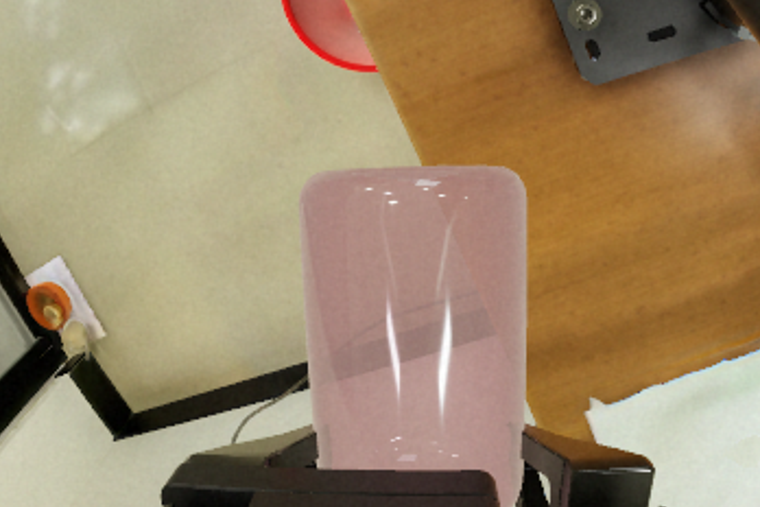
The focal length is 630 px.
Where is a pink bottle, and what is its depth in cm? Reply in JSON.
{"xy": [413, 261], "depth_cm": 14.7}
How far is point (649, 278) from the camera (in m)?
0.342
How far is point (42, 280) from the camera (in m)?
1.266
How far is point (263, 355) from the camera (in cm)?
129.8
